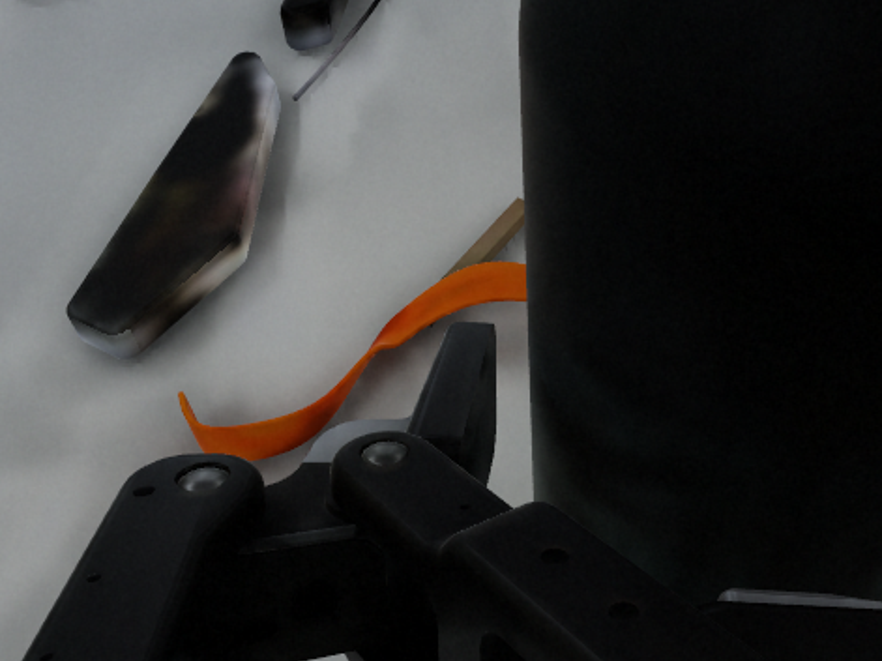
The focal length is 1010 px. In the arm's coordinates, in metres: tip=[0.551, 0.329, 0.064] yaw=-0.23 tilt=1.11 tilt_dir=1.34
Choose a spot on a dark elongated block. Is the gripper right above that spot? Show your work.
Dark elongated block: pixel (161, 266)
Where the gripper would land: (688, 647)
Offset right in the picture ≈ -0.170 m
Offset up in the picture ≈ 0.115 m
Picture right, in the arm's axes = (cos(yaw), sin(yaw)) = (cos(-0.23), sin(-0.23)) = (0.974, -0.228)
Picture up, in the arm's axes = (-sin(yaw), cos(yaw)) = (0.228, 0.974)
Move = offset right × picture right + offset up × picture up = -0.170 × (0.974, -0.228) + 0.115 × (0.228, 0.974) = (-0.139, 0.151) m
Target = tip + move = (0.551, 0.329) + (-0.139, 0.151) = (0.412, 0.480) m
Distance to move = √((-0.139)² + 0.151²) = 0.205 m
Lined up (within 0.02 m)? 0.205 ≥ 0.02, so no
